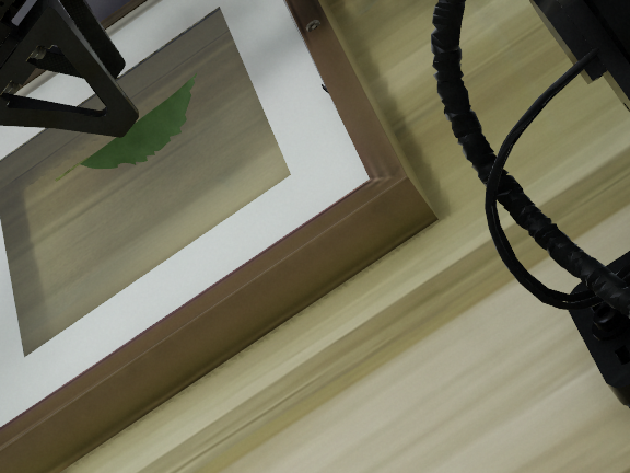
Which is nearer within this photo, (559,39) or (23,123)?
(559,39)

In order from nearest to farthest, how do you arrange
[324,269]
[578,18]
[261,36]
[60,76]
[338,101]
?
[578,18] < [324,269] < [338,101] < [261,36] < [60,76]

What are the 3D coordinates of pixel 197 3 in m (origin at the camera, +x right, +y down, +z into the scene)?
(-0.062, -0.122, 1.243)

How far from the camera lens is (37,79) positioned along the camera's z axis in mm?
1282

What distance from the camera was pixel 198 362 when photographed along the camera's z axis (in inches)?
39.88

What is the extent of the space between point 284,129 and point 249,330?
120 millimetres

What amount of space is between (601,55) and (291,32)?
0.391 metres

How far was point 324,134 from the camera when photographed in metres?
1.065

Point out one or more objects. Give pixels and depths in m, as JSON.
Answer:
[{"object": "green leaf", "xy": [128, 149], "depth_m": 1.154}]

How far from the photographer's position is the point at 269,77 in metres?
1.136

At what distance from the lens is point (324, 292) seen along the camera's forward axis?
3.308 ft

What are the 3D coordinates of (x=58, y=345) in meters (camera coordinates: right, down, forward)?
(-0.115, 0.049, 1.062)

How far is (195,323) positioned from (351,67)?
0.516ft

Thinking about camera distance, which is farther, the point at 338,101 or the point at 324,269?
the point at 338,101

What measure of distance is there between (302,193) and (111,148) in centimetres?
15.6

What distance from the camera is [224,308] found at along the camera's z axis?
100.2 cm

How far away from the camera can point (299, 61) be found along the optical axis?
113.0cm

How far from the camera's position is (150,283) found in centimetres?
105.6
